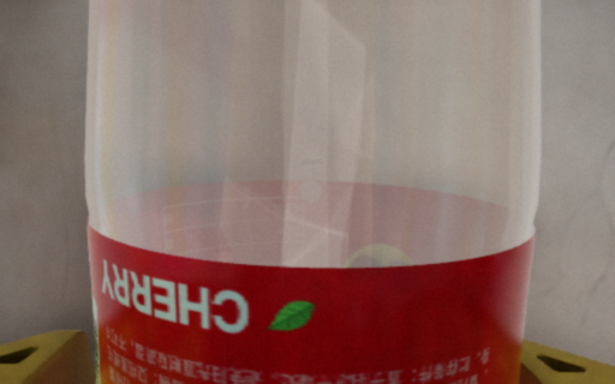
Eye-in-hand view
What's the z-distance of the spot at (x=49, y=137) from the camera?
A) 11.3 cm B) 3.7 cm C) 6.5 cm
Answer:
A
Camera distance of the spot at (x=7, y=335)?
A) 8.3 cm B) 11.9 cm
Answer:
B
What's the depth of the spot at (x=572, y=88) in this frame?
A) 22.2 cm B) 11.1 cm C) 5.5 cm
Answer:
B
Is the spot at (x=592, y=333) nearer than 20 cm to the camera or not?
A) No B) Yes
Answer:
B
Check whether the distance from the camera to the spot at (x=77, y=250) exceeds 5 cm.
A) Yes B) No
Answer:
A
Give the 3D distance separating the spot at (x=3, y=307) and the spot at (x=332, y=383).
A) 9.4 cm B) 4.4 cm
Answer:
A
